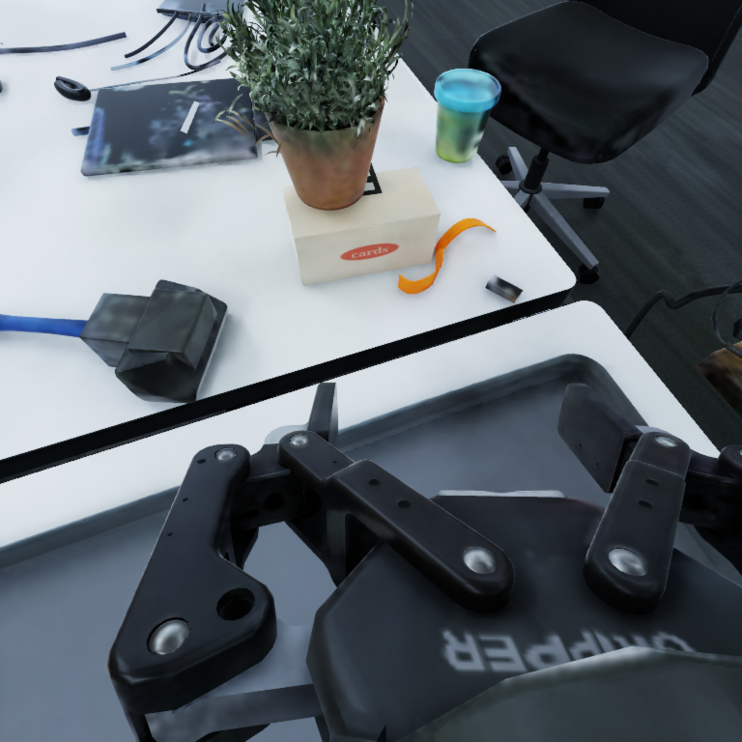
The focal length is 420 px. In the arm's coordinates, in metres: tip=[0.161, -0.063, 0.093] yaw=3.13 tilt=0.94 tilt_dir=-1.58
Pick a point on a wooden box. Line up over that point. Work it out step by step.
Wooden box: pixel (365, 237)
Going straight down, the gripper lands at: (408, 485)
Error right in the image ~ -0.032 m
Error up in the image ~ 0.212 m
Image right, in the arm's axes = (cos(yaw), sin(yaw)) = (cos(3.13), sin(3.13)) = (-1.000, 0.012)
Image up, in the arm's axes = (-sin(yaw), cos(yaw)) = (-0.012, -1.000)
Move = error right * image right + error up * image up = -0.032 * (-1.000, 0.012) + 0.212 * (-0.012, -1.000) = (0.029, -0.212) m
Goal = tip + move = (0.161, -0.063) + (0.029, -0.212) = (0.190, -0.275) m
Length of the move = sqrt(0.029**2 + (-0.212)**2) = 0.214 m
Already lined up (within 0.02 m)? 0.214 >= 0.02, so no
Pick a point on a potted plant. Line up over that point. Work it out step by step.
Potted plant: pixel (338, 96)
Going straight down, the gripper lands at: (408, 485)
Error right in the image ~ -0.051 m
Error up in the image ~ 0.221 m
Image right, in the arm's axes = (cos(yaw), sin(yaw)) = (cos(3.13), sin(3.13)) = (-1.000, 0.012)
Image up, in the arm's axes = (-sin(yaw), cos(yaw)) = (-0.012, -1.000)
Move = error right * image right + error up * image up = -0.051 * (-1.000, 0.012) + 0.221 * (-0.012, -1.000) = (0.048, -0.222) m
Goal = tip + move = (0.161, -0.063) + (0.048, -0.222) = (0.209, -0.285) m
Length of the move = sqrt(0.048**2 + (-0.222)**2) = 0.227 m
Already lined up (within 0.02 m)? 0.227 >= 0.02, so no
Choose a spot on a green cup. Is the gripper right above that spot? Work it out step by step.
Green cup: pixel (460, 138)
Going straight down, the gripper lands at: (408, 485)
Error right in the image ~ 0.075 m
Error up in the image ~ 0.389 m
Image right, in the arm's axes = (cos(yaw), sin(yaw)) = (cos(3.13), sin(3.13)) = (-1.000, 0.012)
Image up, in the arm's axes = (-sin(yaw), cos(yaw)) = (-0.012, -1.000)
Move = error right * image right + error up * image up = 0.075 * (-1.000, 0.012) + 0.389 * (-0.012, -1.000) = (-0.080, -0.388) m
Goal = tip + move = (0.161, -0.063) + (-0.080, -0.388) = (0.081, -0.451) m
Length of the move = sqrt((-0.080)**2 + (-0.388)**2) = 0.396 m
Lined up (within 0.02 m)? 0.396 >= 0.02, so no
